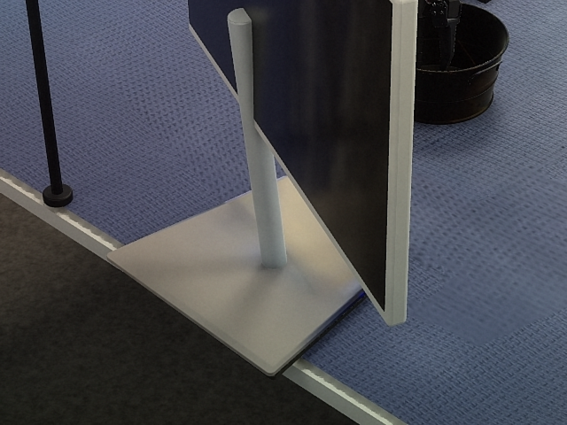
The computer monitor seen at 303,222 and the spot at 433,42: which of them is farther from the lens? Tell me briefly. Answer: Probably the spot at 433,42.
Report the point-to-point distance between the computer monitor seen at 303,222 and the spot at 433,42. I need it in metres. Tell me briefly. Answer: 0.40 m
Who's closer to the camera, the spot at 365,159 or the spot at 195,262? Tell me briefly. Answer: the spot at 365,159
I'd like to know which is nearer the camera: the spot at 265,92 or the spot at 11,127. Tell me briefly. Answer: The spot at 265,92.
